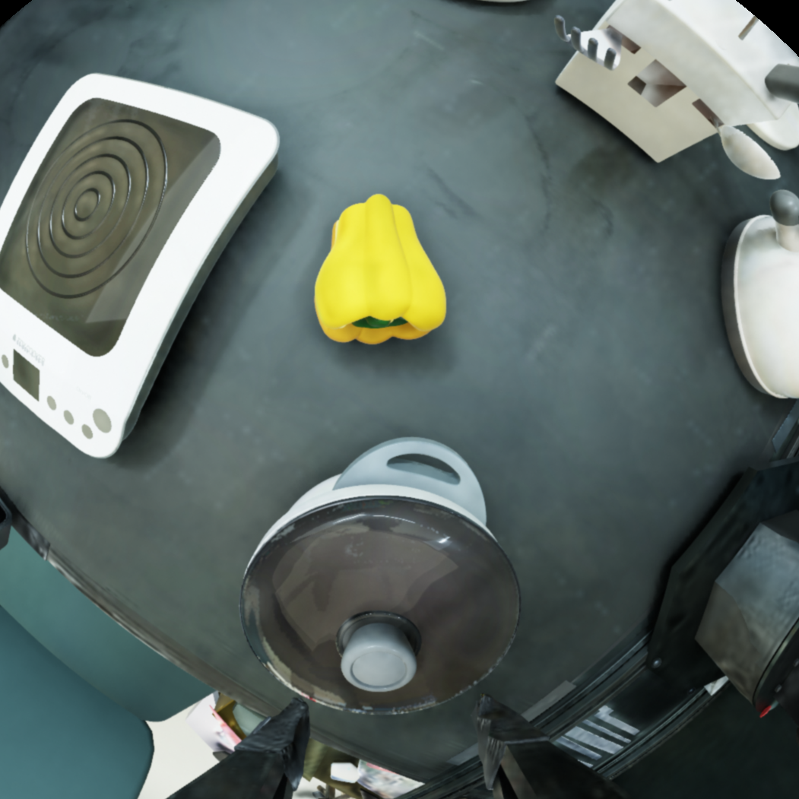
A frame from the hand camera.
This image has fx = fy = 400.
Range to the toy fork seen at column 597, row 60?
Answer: I'd say 74 mm.
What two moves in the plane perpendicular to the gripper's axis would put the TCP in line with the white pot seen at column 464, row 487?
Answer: Jog 28 mm to the right and 54 mm up.
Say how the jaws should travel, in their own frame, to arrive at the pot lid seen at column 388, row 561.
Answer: The TCP reaches the pot lid seen at column 388, row 561 after a tool-frame translation of 1 mm to the left, 36 mm up and 34 mm forward.
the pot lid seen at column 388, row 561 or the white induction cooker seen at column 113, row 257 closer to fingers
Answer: That's the pot lid.
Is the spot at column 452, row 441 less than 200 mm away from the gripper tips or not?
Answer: yes
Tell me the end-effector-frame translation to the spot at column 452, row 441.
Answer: In the tool frame, the offset from the fingertips to the spot at column 452, row 441 is 31 mm to the right, 60 mm up and 102 mm forward.
